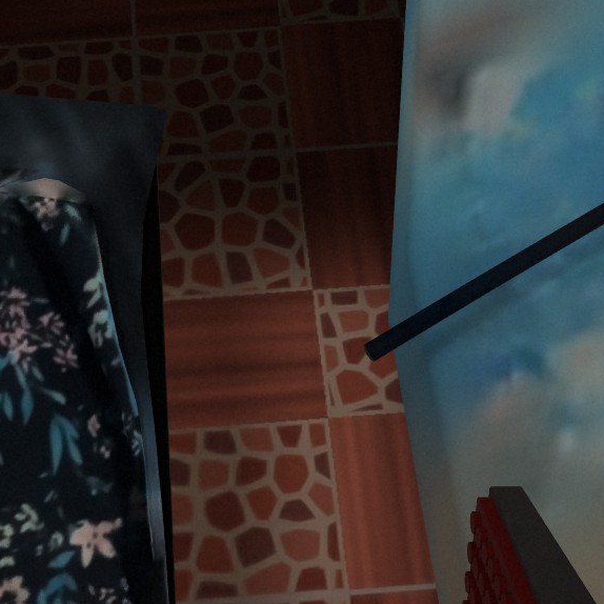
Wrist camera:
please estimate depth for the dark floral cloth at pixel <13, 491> 574mm
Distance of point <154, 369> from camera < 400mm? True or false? False
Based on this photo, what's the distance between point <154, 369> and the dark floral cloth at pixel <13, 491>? 99mm
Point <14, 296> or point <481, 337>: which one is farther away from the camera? Point <481, 337>
